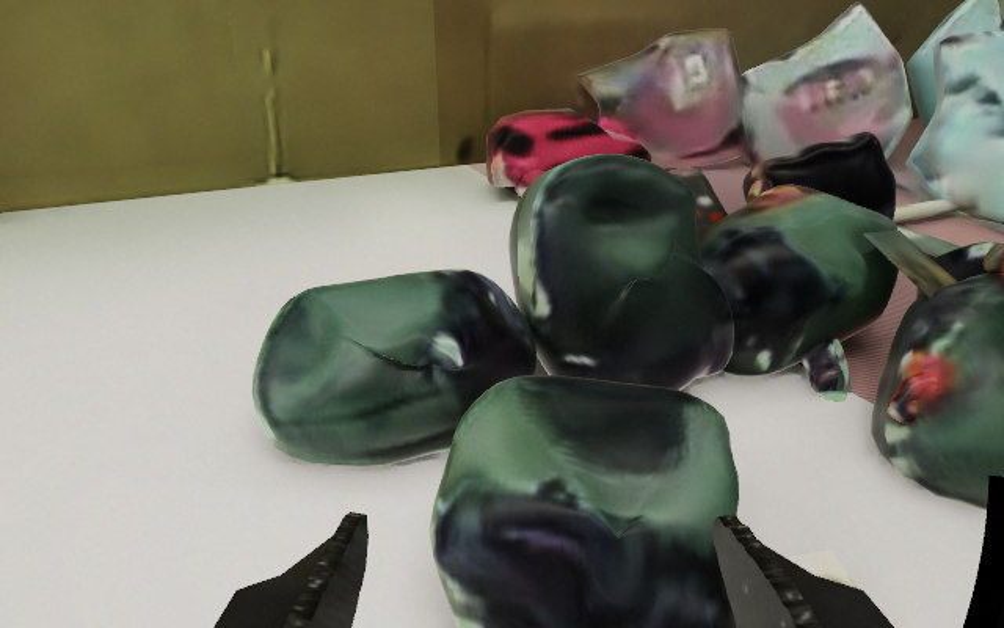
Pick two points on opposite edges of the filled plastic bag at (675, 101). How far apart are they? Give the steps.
Real span ≈ 24.7 cm
Opposite edges: (599, 117), (743, 88)
Apparent span = √((743 - 599)² + (117 - 88)²) = 147 px
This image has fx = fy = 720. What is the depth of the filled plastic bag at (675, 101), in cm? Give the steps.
Depth = focal length · real span / apparent span = 720 · 24.7 / 147 = 121.0 cm
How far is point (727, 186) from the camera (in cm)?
116.1
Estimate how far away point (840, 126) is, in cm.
119.8
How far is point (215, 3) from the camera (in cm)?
104.8
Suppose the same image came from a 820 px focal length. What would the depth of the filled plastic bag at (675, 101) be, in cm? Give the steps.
Depth = focal length · real span / apparent span = 820 · 24.7 / 147 = 137.8 cm
